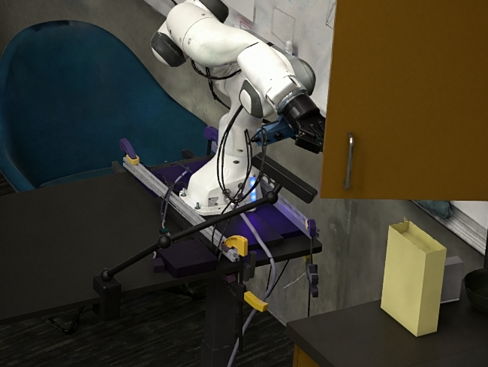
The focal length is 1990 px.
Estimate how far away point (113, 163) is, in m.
5.57
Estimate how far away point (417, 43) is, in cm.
429.7
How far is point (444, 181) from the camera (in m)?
4.45
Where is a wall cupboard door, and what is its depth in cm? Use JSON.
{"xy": [431, 92], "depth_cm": 435.1}
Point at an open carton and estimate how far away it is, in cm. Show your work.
Pixel: (420, 271)
Endpoints: (408, 330), (418, 227)
Size in pixels = √((418 − 408)² + (330 − 227)²) = 103 px
Physical size ≈ 25.5 cm
Distance from the camera = focal length × physical size / size in pixels = 1990 × 25.5 / 103 = 492.7 cm
